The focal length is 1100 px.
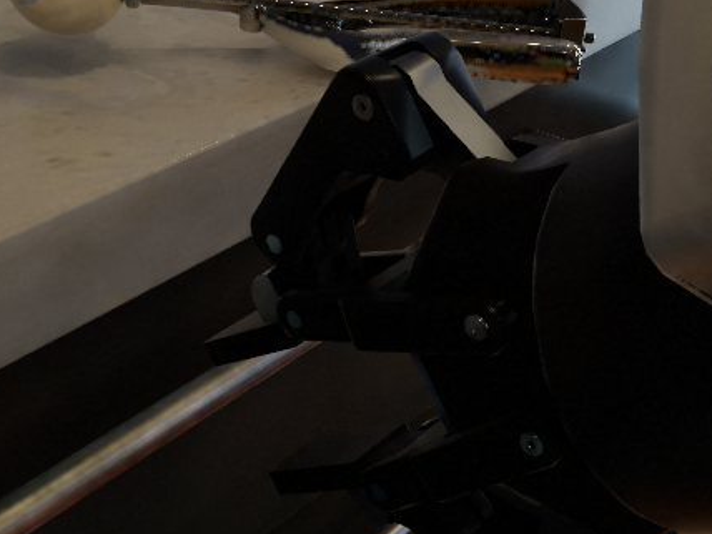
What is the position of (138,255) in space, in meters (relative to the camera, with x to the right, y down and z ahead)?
(-0.065, -0.003, 0.330)

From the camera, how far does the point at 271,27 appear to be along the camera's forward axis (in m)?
0.388

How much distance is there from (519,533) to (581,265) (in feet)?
0.370

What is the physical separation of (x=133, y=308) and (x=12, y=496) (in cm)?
7.8

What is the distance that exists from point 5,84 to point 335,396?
0.641 ft

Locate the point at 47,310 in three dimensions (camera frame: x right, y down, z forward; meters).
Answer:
(-0.087, 0.012, 0.309)

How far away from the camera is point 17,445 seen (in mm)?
343

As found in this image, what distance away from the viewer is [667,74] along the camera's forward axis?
10.2cm

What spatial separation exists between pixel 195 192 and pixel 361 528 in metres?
0.270

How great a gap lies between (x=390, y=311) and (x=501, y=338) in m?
0.027

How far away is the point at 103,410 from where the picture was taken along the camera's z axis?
36.9cm

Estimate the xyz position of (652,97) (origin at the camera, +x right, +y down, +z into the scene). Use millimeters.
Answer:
(27, -16, 103)

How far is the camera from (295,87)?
376 mm

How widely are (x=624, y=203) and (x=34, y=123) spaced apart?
0.751 ft

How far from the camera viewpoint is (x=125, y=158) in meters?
0.327

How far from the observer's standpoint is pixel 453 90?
0.219m

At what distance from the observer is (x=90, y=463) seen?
0.322m

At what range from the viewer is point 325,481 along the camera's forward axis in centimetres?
27.6
